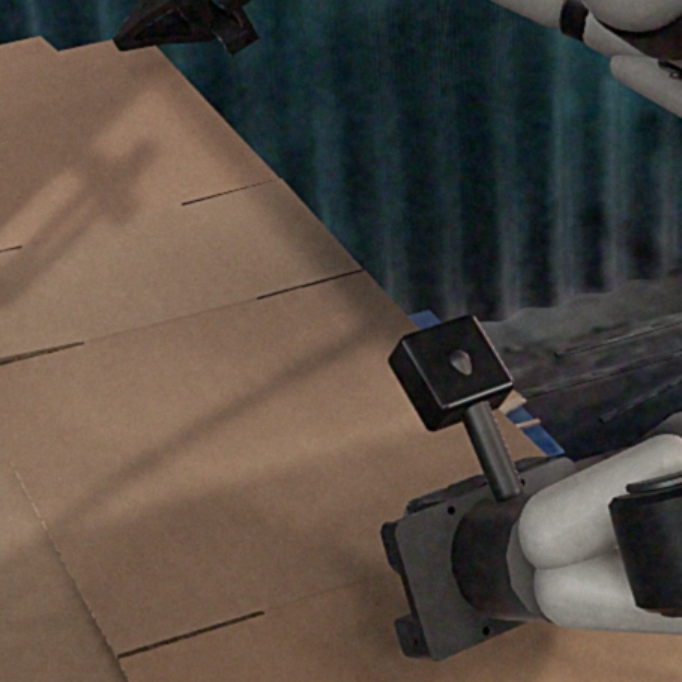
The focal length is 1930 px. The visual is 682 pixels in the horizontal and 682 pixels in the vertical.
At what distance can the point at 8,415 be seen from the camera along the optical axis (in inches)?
45.86

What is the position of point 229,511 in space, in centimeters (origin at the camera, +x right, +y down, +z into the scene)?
(-6.1, 9.4, 105.8)

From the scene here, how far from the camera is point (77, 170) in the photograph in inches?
57.26

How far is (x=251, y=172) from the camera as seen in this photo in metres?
1.429

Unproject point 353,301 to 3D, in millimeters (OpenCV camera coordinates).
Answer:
(8, -26, 1257)

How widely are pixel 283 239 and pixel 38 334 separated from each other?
7.51 inches

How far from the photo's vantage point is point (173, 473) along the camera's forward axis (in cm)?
109.7

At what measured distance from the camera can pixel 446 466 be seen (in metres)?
1.080

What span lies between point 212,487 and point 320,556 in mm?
98

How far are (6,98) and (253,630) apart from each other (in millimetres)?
742

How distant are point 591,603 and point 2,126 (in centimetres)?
86.4

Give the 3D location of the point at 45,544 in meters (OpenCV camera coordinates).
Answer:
(-0.160, 0.110, 1.048)

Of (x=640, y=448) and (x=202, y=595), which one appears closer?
(x=640, y=448)

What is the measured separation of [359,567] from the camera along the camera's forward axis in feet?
3.275

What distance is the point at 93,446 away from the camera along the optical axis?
1.128 metres

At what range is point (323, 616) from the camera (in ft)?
3.160

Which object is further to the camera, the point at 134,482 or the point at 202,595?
the point at 134,482

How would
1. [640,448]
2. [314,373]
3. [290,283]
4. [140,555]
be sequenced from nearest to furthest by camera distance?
[640,448] → [140,555] → [314,373] → [290,283]

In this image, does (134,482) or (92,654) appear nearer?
(92,654)

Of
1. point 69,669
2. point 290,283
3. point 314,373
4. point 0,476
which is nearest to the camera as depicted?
point 69,669

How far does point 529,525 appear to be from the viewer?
81.1cm

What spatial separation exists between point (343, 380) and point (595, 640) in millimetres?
295

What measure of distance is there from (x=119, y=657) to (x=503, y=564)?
229 mm
